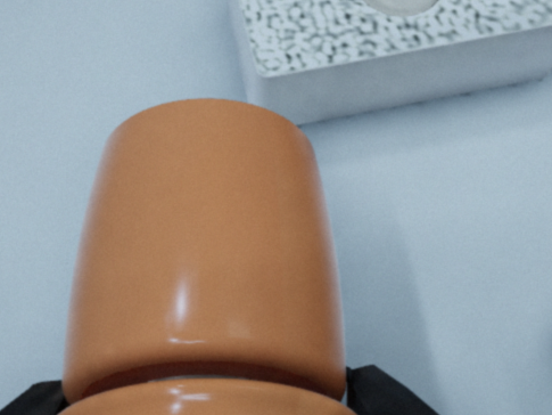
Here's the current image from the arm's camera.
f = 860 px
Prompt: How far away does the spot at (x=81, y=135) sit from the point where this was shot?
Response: 19.3 cm

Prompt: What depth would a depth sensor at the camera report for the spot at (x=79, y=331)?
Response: 10.3 cm

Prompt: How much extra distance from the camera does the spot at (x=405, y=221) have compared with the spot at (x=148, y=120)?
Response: 7.1 cm

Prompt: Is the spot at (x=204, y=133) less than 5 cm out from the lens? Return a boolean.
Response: false

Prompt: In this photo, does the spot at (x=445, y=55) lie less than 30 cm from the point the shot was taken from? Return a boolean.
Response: true

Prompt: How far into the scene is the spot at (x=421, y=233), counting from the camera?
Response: 18.6 cm

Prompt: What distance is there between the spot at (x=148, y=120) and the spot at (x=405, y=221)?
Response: 8.6 cm

